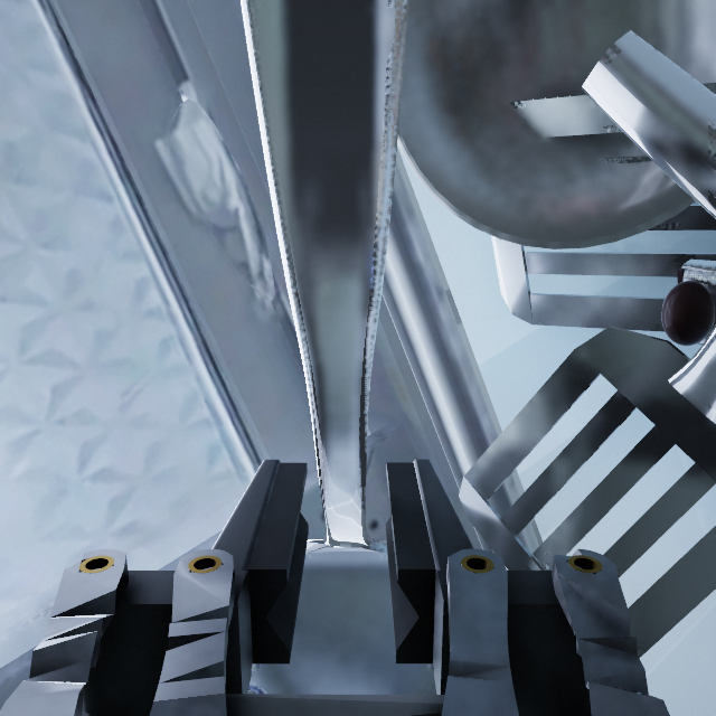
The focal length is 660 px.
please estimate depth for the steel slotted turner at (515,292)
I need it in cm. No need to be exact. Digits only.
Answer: 24
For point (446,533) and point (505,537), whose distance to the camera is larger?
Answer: point (505,537)
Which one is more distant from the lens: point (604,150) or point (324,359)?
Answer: point (604,150)
